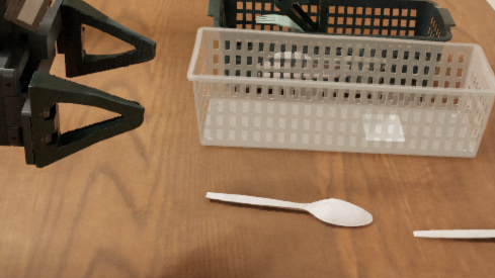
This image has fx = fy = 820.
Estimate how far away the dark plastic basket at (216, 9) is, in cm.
102.3
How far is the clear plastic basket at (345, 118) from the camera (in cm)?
88.0
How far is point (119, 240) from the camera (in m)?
0.764
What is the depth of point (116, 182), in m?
0.841
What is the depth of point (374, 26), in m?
1.101
